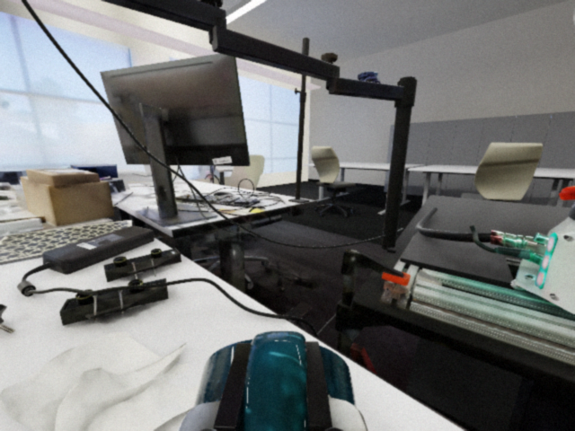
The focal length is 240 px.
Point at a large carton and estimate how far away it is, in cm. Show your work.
Pixel: (93, 203)
Edges: (65, 224), (68, 185)
Apparent span = sqrt((68 - 65)^2 + (224 - 185)^2) = 39 px
Actual span ≈ 13.0 cm
Distance = focal length * actual span / apparent span = 240 * 13.0 / 39 = 80.0 cm
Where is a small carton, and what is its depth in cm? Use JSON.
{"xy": [48, 176], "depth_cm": 76.0}
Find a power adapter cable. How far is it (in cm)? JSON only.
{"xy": [24, 289], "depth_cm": 39.7}
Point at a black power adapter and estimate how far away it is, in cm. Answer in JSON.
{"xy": [76, 251], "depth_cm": 51.4}
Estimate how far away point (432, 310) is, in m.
0.354
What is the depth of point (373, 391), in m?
0.247
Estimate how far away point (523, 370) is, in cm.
28.4
